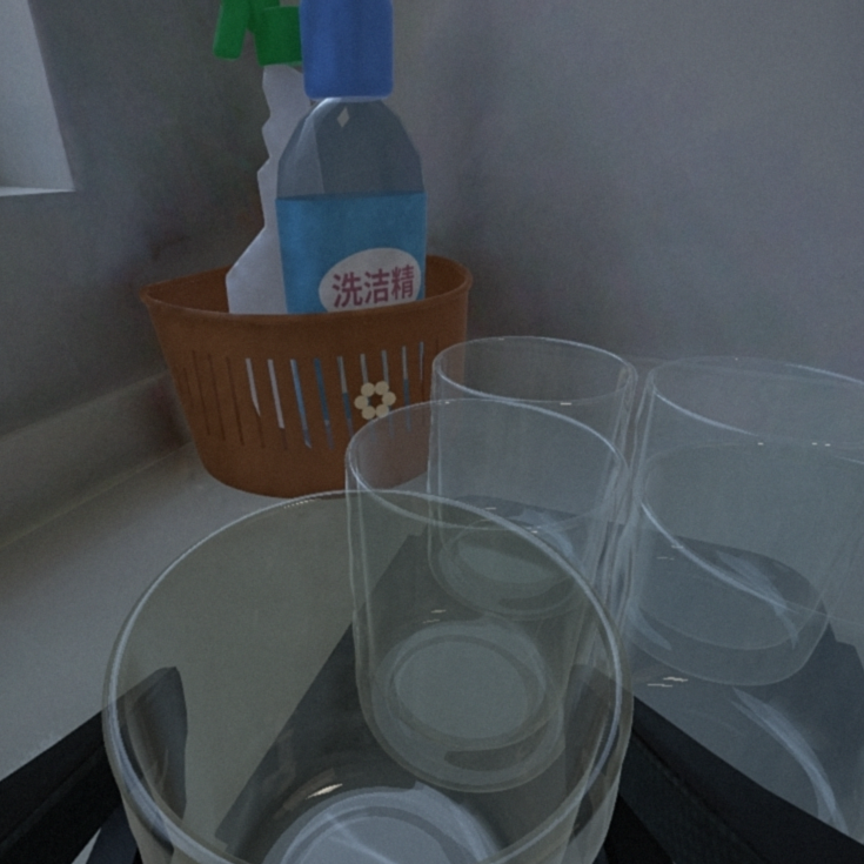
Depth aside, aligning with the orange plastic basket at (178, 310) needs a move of nine centimetres to the left and four centimetres up.
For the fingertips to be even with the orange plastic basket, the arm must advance twenty centimetres.
